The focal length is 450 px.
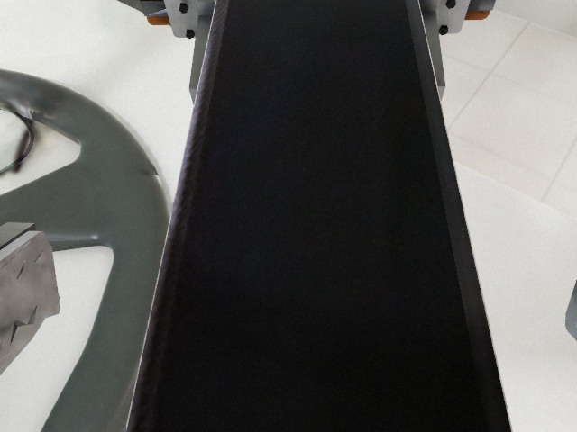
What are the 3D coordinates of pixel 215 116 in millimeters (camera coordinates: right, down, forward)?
(-17, -24, 108)

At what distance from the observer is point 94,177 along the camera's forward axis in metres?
0.380

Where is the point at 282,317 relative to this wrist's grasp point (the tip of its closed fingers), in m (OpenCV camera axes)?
(-0.004, 0.008, 0.010)

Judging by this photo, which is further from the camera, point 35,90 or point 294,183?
point 35,90

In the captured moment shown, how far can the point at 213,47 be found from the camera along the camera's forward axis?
12.3 centimetres

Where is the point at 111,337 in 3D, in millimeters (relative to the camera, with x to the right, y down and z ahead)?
(-119, 82, 301)

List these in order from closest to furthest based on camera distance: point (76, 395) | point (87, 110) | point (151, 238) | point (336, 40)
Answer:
point (336, 40) < point (76, 395) < point (151, 238) < point (87, 110)

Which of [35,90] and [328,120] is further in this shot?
[35,90]

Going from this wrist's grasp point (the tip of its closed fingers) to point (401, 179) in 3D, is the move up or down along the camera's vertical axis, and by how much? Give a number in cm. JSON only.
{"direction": "up", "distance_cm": 1.8}

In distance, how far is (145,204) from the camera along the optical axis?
361 mm

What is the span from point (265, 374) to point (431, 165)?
56mm

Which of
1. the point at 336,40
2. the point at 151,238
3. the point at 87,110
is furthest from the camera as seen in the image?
the point at 87,110

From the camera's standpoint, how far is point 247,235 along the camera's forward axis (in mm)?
90

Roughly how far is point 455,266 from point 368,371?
0.026 metres

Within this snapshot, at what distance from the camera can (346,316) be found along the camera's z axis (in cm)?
8.0

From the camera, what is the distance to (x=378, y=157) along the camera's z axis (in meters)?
0.099

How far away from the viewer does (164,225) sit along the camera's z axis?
0.356 m

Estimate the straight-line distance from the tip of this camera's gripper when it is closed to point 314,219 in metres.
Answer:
0.023

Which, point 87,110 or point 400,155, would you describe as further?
point 87,110

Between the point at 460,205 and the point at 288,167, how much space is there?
3.7cm

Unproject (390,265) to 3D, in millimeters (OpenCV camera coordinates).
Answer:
(19, 9, 84)

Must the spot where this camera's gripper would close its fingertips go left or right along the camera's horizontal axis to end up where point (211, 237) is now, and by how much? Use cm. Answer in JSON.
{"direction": "left", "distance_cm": 1.9}

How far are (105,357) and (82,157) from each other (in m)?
0.186

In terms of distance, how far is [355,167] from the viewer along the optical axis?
0.320ft

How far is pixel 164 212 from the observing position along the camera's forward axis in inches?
14.35

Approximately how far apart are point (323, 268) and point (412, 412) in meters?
0.029

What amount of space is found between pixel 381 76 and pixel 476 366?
0.072 meters
